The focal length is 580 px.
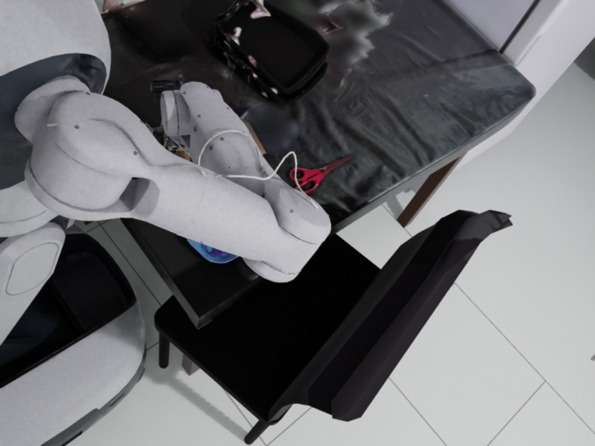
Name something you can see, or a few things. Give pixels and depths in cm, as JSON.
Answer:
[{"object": "red scissors", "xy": [311, 174], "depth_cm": 130.2}, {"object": "black container", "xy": [266, 56], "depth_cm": 138.6}]

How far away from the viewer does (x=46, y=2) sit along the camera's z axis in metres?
0.652

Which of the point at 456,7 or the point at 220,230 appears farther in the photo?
the point at 456,7

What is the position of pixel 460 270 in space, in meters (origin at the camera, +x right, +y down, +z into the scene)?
(0.306, 0.090, 1.084)

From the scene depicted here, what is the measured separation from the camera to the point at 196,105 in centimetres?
92.9

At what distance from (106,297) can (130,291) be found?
80mm

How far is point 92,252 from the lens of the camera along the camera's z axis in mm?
1678

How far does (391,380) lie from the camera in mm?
1935

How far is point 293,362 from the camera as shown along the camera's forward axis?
1418 millimetres

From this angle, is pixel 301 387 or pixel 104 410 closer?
pixel 301 387

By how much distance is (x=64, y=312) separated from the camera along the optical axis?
5.552ft

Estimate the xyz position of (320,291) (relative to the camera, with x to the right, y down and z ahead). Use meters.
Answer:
(0.061, 0.182, 1.523)

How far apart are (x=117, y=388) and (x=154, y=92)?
2.565 feet

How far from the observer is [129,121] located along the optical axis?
2.209ft

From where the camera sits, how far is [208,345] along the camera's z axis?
1394mm

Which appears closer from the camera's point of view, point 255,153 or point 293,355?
point 255,153

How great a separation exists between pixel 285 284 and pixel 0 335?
66.7 cm

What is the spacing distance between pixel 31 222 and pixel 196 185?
0.427 m
